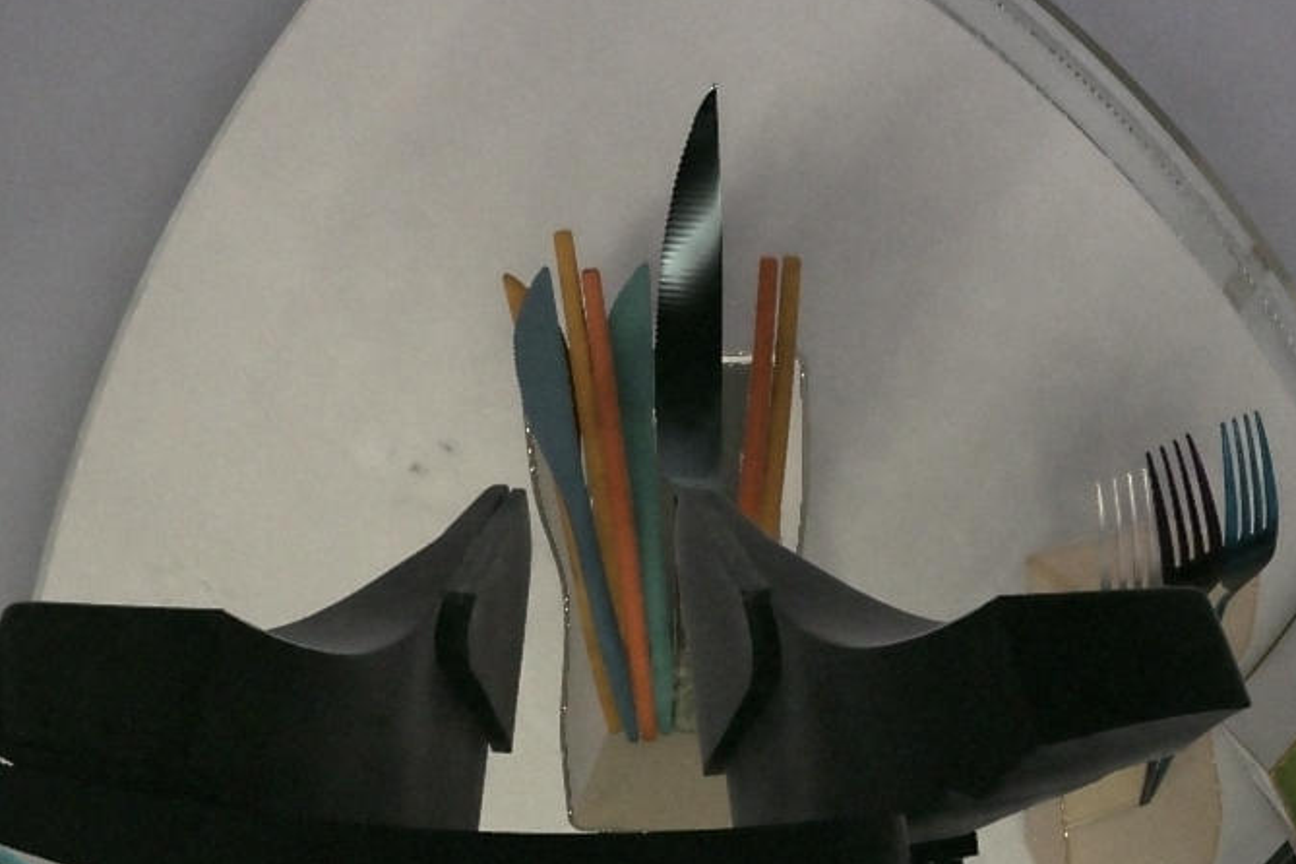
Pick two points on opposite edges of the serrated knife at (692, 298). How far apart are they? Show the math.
Physical size ≈ 1.6 cm
Opposite edges: (659, 298), (722, 298)
Apparent size = 722 − 659 = 63 px
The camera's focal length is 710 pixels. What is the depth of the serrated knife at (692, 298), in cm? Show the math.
Distance from the camera = focal length × physical size / apparent size = 710 × 1.6 / 63 = 18.0 cm
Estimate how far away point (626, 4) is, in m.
0.219
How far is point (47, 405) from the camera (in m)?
0.284
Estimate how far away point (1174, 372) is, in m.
0.219
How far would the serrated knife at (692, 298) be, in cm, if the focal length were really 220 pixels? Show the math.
Distance from the camera = focal length × physical size / apparent size = 220 × 1.6 / 63 = 5.6 cm
